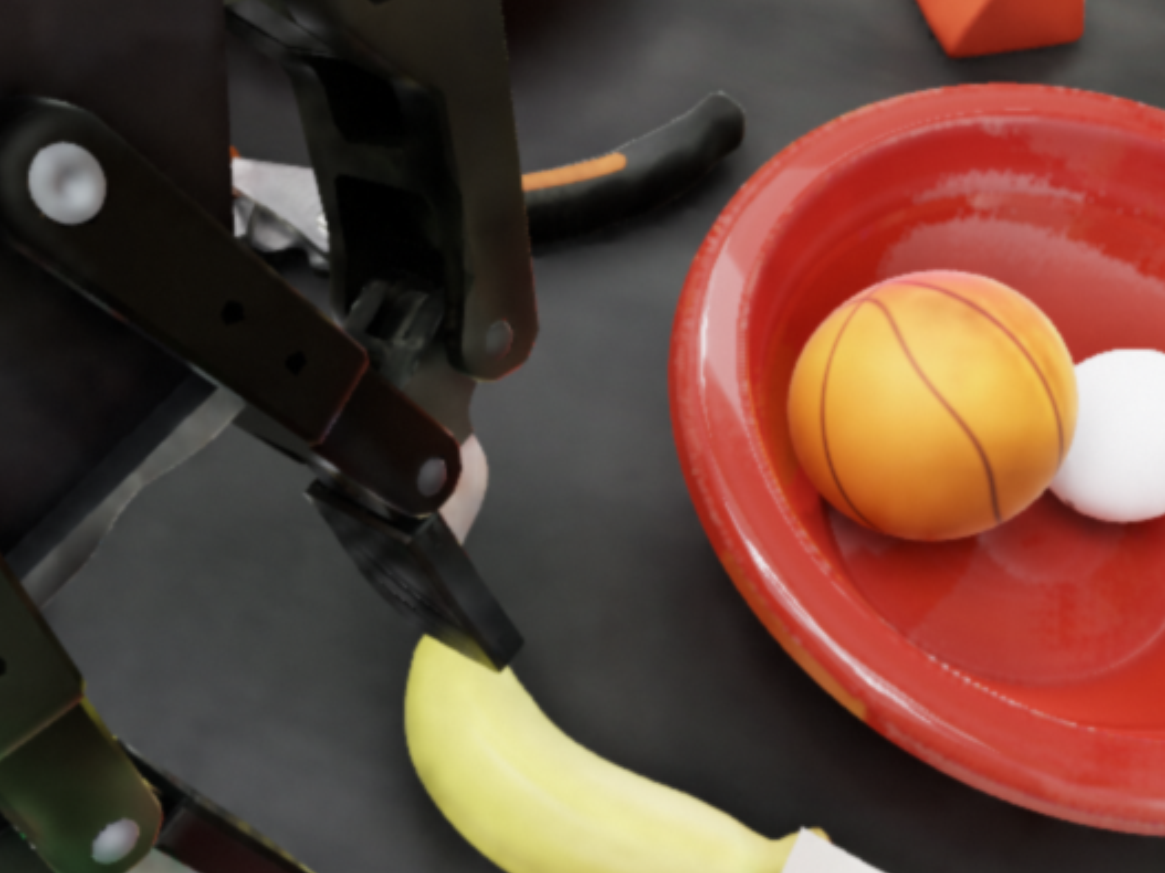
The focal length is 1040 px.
<question>Tell me how wide the orange ball at 885,445 is. Measure in meters.</question>
<answer>The physical width of the orange ball at 885,445 comes out to 0.059 m.</answer>
